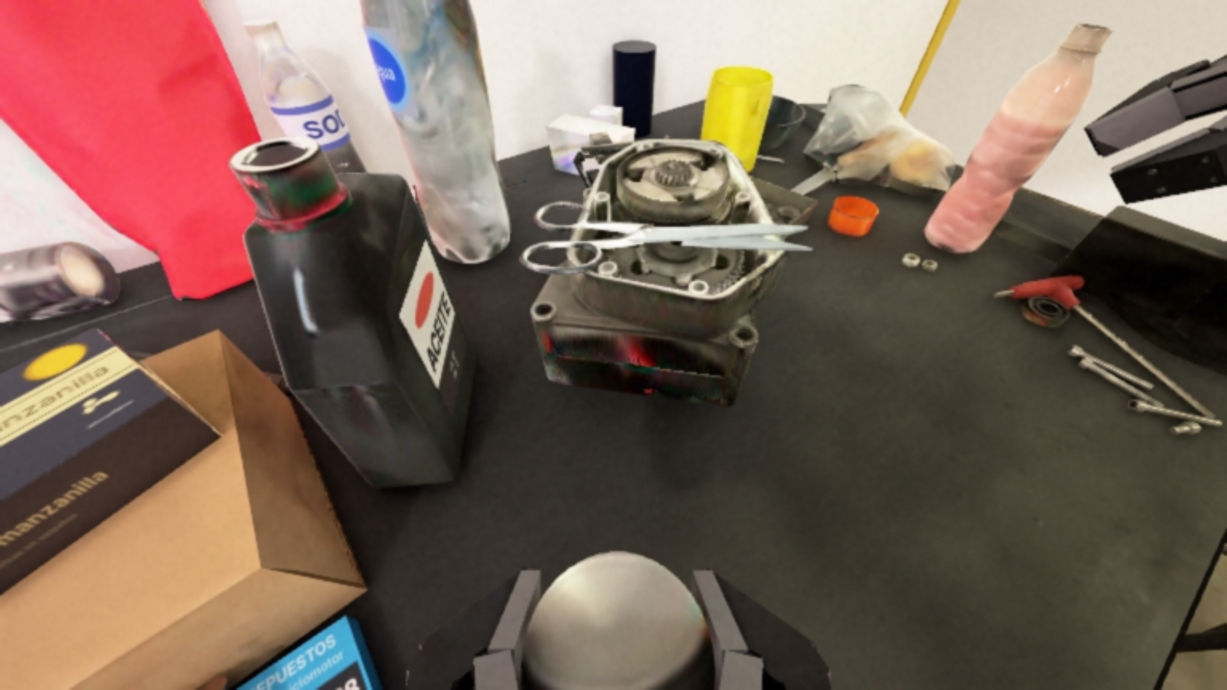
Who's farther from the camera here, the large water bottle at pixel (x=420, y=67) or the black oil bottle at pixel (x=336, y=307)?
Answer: the large water bottle
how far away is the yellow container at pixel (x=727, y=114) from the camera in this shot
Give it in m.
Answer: 0.552 m
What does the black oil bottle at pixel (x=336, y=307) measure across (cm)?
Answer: 10.8 cm
